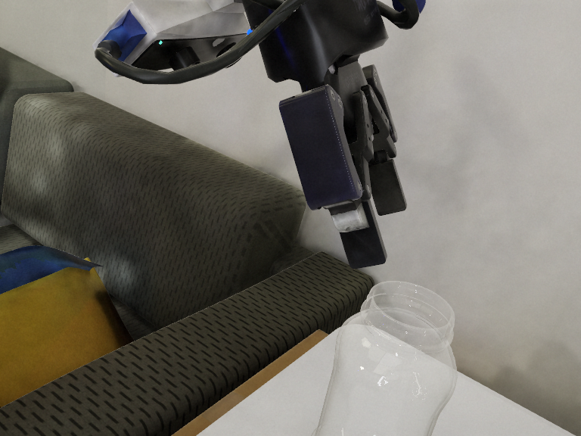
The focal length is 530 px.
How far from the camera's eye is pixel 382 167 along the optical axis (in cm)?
37.6

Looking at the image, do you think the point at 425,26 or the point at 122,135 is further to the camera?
the point at 122,135

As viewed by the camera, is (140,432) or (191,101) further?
(191,101)

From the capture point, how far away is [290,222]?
860mm

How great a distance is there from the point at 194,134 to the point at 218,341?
0.515 meters

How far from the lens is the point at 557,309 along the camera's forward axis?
2.313ft

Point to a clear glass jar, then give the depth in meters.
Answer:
(403, 328), 0.336 meters

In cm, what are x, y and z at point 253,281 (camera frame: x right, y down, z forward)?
(-5.8, 9.9, 83.8)

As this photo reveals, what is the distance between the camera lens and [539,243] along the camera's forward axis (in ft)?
2.293

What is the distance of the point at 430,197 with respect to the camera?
77.5cm

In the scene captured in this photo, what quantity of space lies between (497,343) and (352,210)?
22.90 inches

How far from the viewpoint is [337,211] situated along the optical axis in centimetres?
28.5

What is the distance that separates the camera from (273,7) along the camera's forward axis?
24.6 centimetres

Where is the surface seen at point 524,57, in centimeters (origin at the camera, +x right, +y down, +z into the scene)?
(28.9, -19.8, 65.8)

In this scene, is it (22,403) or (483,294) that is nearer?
(22,403)

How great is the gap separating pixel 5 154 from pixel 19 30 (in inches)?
15.77

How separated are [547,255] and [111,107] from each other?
2.825 feet

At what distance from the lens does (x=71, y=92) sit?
1145 mm
